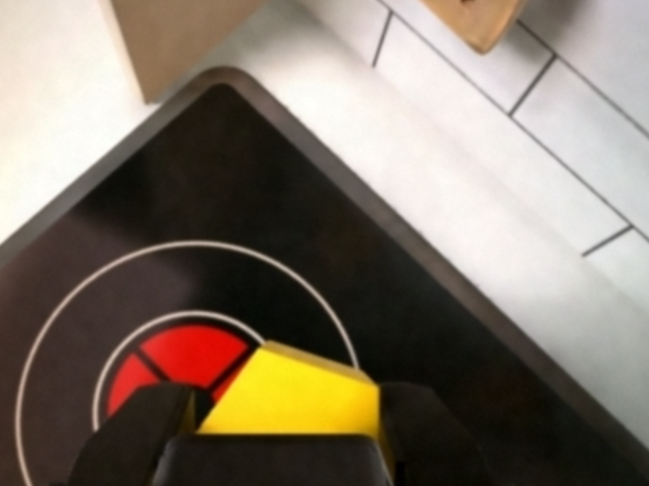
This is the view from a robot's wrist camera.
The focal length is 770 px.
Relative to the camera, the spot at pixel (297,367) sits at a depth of 14.8 cm.
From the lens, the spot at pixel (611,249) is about 24.8 cm away.
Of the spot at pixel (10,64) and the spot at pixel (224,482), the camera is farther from the spot at pixel (10,64).
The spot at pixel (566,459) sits 24.3 cm from the camera.
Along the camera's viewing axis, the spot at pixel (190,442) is 9.9 cm out.
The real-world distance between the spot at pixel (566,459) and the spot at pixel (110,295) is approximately 15.3 cm.
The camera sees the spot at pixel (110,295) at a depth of 24.4 cm.
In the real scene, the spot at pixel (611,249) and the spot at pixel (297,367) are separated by 14.0 cm, point to point.
